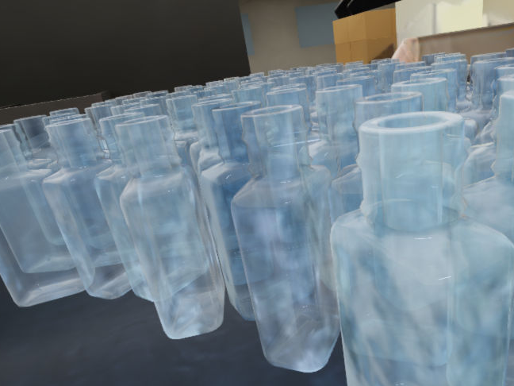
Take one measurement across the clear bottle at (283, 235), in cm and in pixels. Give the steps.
Actual span ≈ 8.1 cm
Edges: (276, 105), (291, 369)
Apparent span = √((291 - 276)² + (369 - 105)²) = 264 px
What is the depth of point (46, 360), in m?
0.146
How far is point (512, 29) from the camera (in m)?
0.848
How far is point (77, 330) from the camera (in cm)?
16.1
